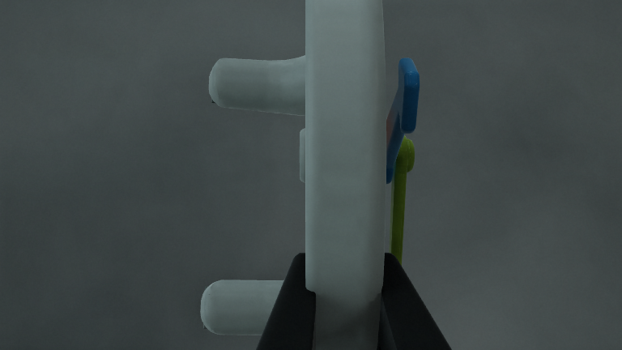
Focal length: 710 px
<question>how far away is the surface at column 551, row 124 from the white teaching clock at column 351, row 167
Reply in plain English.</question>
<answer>Roughly 22.6cm in a straight line.</answer>
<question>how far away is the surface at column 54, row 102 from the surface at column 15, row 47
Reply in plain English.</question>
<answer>Roughly 2.3cm in a straight line.</answer>
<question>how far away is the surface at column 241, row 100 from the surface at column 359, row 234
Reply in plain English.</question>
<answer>Roughly 8.8cm in a straight line.</answer>
